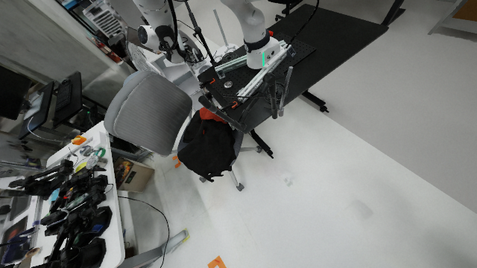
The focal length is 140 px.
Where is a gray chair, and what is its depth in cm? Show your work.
Position in the image: (131, 111)
Edges: (139, 146), (168, 79)
Size in the image = √((168 − 139)² + (146 − 79)²) = 73 px
Real size ≈ 44.4 cm
Distance = focal length × real size ÷ size in the image = 140 × 44.4 ÷ 73 = 85.2 cm
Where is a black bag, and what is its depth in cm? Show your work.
Position in the image: (203, 160)
Edges: (197, 174), (222, 121)
Size in the image = √((222 − 197)² + (174 − 121)²) = 59 px
Real size ≈ 34.8 cm
Distance = focal length × real size ÷ size in the image = 140 × 34.8 ÷ 59 = 82.6 cm
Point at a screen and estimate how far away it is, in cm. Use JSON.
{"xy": [10, 91], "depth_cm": 138.7}
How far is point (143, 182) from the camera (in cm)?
156.5
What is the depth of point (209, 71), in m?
0.973
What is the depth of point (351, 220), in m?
1.032
